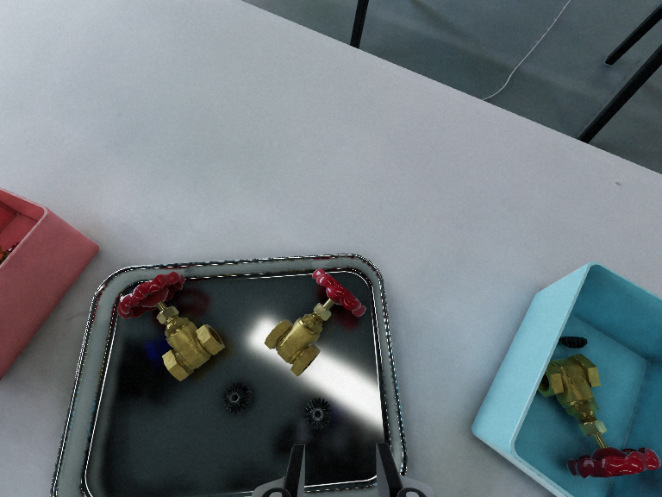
what is the distance from camera to point column 577, row 87 minus the distance to the brass valve at column 177, row 332
117.6 cm.

Roughly how far is point column 577, row 87 from the brass valve at column 177, row 332 in the actual scene?
186.2 cm.

Compute the depth of the black gear at column 230, row 398 in camera coordinates.
22.8 cm.

What's the camera depth reading for point column 104, row 359?
24.6 cm.

Hey, which is nearer the camera, point column 540, row 357 or point column 633, row 384?
Point column 540, row 357.

Estimate the real-world distance between the black gear at column 230, row 398 and point column 633, row 384.
30.9 cm.

Estimate how far from the lens point column 595, row 346 is.
25.5 cm.

